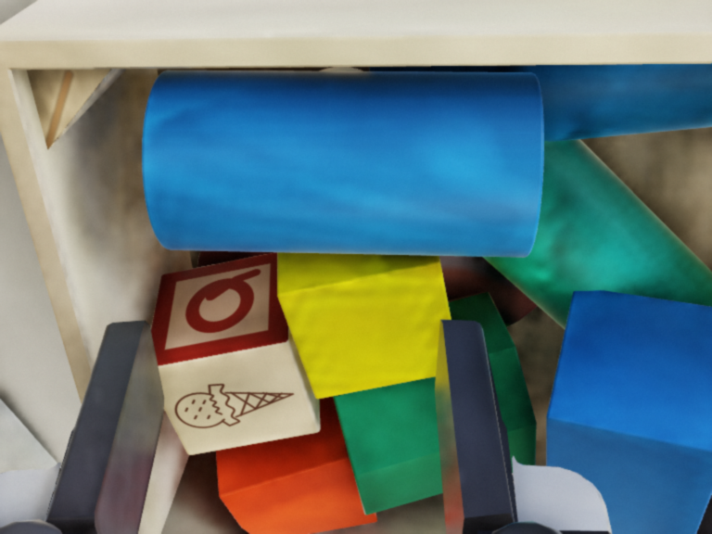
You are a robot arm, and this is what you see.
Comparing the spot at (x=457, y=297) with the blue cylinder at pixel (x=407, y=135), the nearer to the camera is the blue cylinder at pixel (x=407, y=135).
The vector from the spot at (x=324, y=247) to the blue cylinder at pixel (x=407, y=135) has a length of 2.3 cm.
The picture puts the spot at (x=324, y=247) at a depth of 13.1 cm.
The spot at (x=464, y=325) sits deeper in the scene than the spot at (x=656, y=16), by 2.1 cm.
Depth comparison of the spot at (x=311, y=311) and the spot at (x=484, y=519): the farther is the spot at (x=311, y=311).
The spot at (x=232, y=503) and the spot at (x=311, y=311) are 5.7 cm apart.
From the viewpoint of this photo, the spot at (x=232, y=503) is 18.0 cm away.
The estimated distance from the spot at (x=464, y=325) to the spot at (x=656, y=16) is 5.2 cm.
